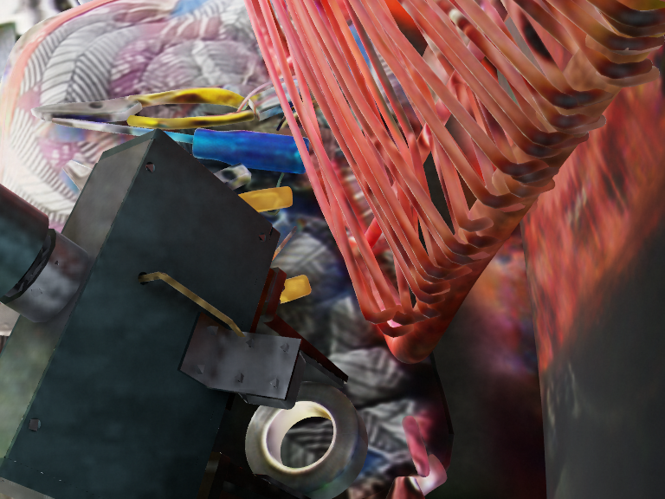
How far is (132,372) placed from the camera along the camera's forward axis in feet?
0.904

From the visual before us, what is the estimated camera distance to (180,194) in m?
0.308

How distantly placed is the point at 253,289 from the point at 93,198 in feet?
0.268

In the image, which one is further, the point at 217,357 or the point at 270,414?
the point at 270,414

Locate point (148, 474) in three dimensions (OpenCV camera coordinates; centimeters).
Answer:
(-7.0, 8.6, 27.4)

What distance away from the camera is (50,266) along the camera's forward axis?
261 millimetres

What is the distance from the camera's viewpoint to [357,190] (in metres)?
0.557

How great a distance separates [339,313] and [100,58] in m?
0.301

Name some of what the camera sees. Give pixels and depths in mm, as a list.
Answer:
- yellow handled cutters (220, 96): 580 mm

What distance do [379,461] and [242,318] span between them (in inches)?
5.78

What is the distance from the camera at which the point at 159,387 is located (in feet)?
0.932

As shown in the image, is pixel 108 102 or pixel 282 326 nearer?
pixel 282 326

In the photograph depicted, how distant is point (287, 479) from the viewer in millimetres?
365

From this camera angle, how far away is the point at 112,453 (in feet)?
0.863

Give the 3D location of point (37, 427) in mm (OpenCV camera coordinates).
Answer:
(-101, 61, 243)

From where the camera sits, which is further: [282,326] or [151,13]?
[151,13]

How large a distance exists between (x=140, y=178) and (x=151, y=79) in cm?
33.0

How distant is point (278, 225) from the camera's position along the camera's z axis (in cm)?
52.9
